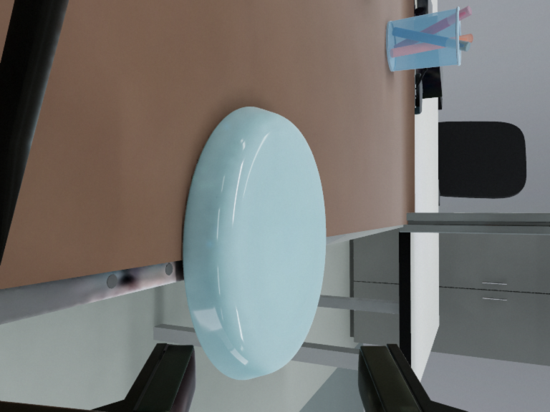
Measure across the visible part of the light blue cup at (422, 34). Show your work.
Actual size ≈ 8.3 cm
Opposite edges: (421, 15), (426, 67)
Size in the image = sqrt((426 - 421)^2 + (67 - 15)^2) = 52 px
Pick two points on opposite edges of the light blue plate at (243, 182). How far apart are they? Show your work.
Actual size ≈ 16.5 cm
Opposite edges: (254, 106), (254, 378)
Size in the image = 378 - 106 = 272 px
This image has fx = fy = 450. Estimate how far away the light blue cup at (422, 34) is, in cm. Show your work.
Depth = focal length * actual size / size in the image = 450 * 8.3 / 52 = 71.8 cm
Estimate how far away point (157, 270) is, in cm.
21.9
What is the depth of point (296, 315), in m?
0.315
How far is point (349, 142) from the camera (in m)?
0.535
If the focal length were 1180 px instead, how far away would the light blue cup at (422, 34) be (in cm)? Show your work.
Depth = focal length * actual size / size in the image = 1180 * 8.3 / 52 = 188.3 cm
